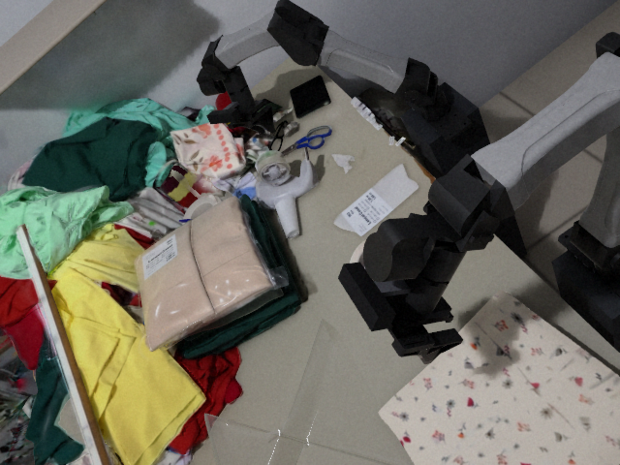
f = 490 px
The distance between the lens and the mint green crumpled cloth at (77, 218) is 112.2 cm.
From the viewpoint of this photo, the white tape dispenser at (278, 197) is 128.7 cm away.
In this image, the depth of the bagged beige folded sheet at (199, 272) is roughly 104.1 cm.
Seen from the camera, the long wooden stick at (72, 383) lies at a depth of 98.8 cm.
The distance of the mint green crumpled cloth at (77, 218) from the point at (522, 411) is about 97.7 cm.
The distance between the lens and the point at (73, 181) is 133.3 cm.
